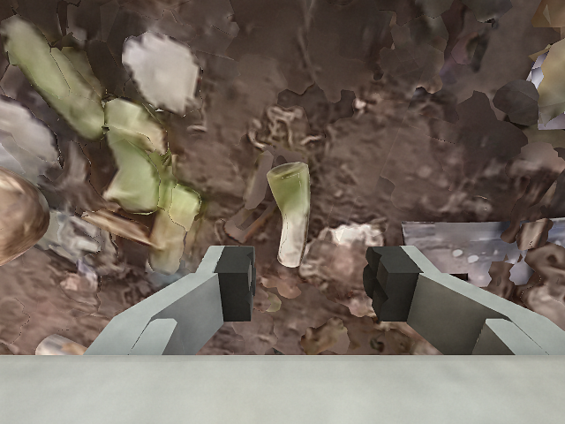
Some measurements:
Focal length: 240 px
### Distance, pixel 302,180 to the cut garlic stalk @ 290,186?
0.6 centimetres.

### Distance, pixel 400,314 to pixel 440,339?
1.1 centimetres.

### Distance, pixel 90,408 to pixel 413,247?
8.2 centimetres.

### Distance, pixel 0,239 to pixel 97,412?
12.2 centimetres.

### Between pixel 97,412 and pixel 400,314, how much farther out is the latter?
4.5 centimetres.

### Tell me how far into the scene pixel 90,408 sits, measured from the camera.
2.8 centimetres.

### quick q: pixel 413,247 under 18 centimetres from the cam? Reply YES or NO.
YES.

